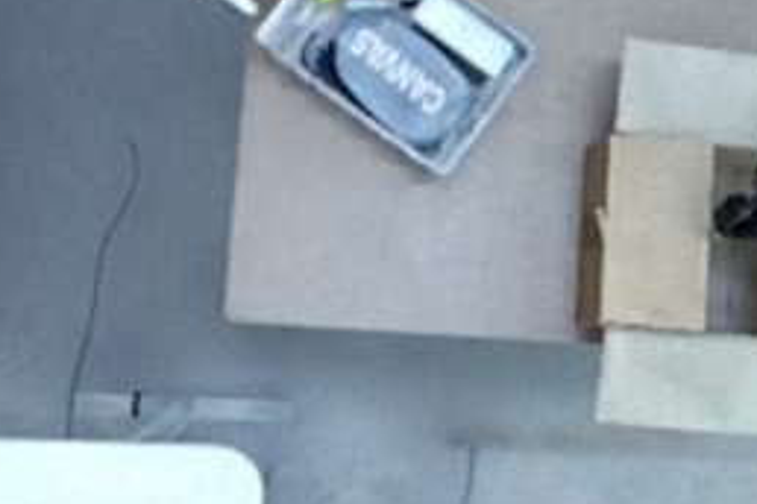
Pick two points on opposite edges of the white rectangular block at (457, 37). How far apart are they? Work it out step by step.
True size: about 13.5 cm
Endpoints: (416, 7), (500, 69)
Apparent size = sqrt((500 - 416)^2 + (69 - 7)^2) = 104 px
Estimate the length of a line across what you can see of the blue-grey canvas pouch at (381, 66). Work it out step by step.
True size: about 20.4 cm
Endpoints: (337, 33), (463, 128)
Apparent size = sqrt((463 - 337)^2 + (128 - 33)^2) = 158 px
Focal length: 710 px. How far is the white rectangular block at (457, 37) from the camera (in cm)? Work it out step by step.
Distance = focal length * true size / apparent size = 710 * 13.5 / 104 = 92.2 cm
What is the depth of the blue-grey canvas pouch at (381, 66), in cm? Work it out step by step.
Distance = focal length * true size / apparent size = 710 * 20.4 / 158 = 91.7 cm
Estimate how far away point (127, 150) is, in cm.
179.1
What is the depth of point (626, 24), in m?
1.006
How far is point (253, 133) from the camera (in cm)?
93.5
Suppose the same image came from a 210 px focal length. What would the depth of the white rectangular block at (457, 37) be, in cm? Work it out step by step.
Distance = focal length * true size / apparent size = 210 * 13.5 / 104 = 27.3 cm
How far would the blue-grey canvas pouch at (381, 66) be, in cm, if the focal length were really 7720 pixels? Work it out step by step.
Distance = focal length * true size / apparent size = 7720 * 20.4 / 158 = 996.8 cm
